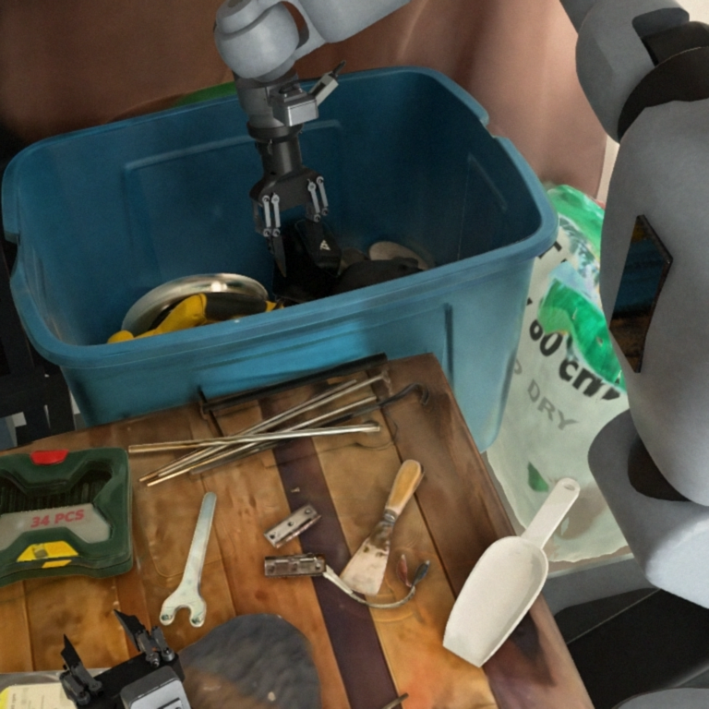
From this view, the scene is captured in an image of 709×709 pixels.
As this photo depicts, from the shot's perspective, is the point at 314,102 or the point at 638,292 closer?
the point at 638,292

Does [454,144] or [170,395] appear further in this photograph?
[454,144]

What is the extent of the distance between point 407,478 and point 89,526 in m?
0.35

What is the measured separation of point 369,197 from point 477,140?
26.5 cm

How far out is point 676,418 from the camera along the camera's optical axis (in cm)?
105.6

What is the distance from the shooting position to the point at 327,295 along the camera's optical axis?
1.83 m

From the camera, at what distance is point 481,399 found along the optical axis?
1.64 meters

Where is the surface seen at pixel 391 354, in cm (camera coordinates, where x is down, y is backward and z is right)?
(-0.1, -153.0, 4.7)

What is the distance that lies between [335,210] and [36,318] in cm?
62.7

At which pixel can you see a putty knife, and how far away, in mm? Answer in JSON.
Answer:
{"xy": [360, 573], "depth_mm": 1296}

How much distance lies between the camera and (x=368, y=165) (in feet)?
6.16

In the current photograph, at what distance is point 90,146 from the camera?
1726 mm

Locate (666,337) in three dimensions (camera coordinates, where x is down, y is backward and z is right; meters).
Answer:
(-0.014, -1.016, 0.262)

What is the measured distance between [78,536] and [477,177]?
2.512 ft

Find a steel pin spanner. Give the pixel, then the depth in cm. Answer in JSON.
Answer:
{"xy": [192, 583], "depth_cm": 128.4}

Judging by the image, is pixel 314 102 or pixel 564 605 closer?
pixel 314 102

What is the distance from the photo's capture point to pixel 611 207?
1084 millimetres

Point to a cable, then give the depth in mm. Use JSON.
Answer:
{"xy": [401, 570], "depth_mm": 1290}

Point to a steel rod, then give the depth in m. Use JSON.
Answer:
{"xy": [234, 441], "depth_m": 1.400}

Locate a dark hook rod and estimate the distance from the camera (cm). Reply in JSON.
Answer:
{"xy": [359, 411], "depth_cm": 143.9}

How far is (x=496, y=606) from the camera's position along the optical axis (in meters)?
1.27

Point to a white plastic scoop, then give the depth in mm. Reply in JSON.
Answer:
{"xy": [505, 589], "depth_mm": 1287}

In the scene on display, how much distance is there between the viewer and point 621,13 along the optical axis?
1149 mm
